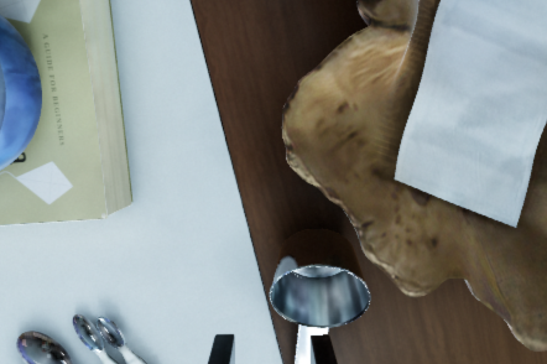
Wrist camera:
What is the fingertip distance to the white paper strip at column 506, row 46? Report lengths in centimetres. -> 20.2
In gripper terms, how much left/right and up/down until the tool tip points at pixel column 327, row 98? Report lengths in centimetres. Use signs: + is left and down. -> -2.8, -9.8
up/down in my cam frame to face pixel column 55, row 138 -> up
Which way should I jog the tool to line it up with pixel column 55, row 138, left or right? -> left
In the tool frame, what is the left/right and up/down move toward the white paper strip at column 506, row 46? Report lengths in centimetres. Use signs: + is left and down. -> -13.5, -12.9
